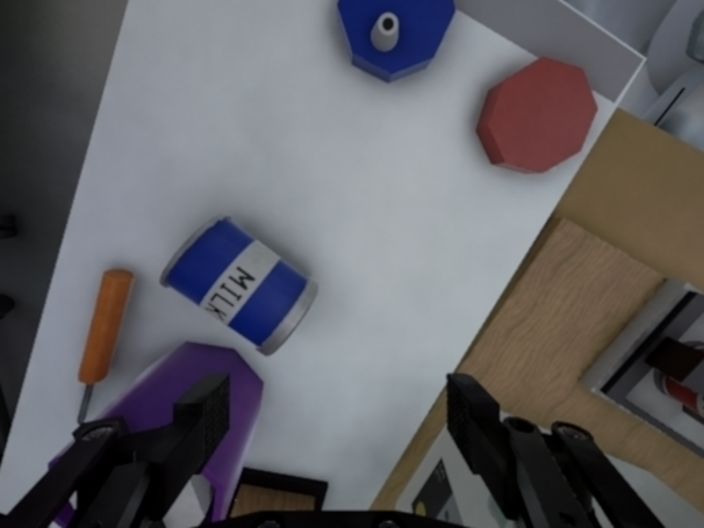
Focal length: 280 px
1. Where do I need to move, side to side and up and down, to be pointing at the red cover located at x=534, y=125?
right by 11.3 cm, up by 12.2 cm
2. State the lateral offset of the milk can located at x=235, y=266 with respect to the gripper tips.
left by 5.5 cm
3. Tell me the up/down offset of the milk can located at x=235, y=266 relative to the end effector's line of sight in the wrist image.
up by 4.0 cm
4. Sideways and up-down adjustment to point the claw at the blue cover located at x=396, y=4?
right by 3.0 cm, up by 18.0 cm
